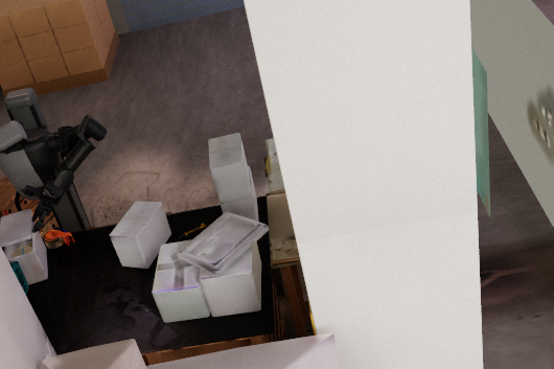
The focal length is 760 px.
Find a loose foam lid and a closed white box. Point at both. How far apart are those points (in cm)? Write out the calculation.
Loose foam lid: at (237, 230), depth ≈ 332.0 cm
Closed white box: at (136, 225), depth ≈ 362.6 cm
Gap in the image plane ≈ 47.7 cm
Depth gap = 362.6 - 332.0 = 30.6 cm
Total distance = sqrt(gap in the image plane^2 + depth gap^2) = sqrt(47.7^2 + 30.6^2) = 56.7 cm
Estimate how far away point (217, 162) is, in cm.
351.8
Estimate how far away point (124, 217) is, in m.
3.699
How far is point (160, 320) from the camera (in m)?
3.346
